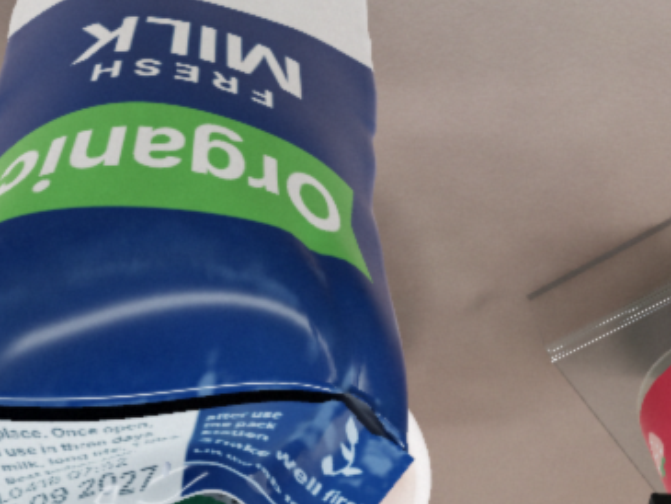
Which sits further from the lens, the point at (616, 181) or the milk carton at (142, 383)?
The point at (616, 181)
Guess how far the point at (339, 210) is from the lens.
5.6 in
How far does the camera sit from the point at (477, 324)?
14.6 in
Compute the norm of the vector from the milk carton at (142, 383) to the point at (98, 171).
1.1 in
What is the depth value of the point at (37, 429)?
4.7 in
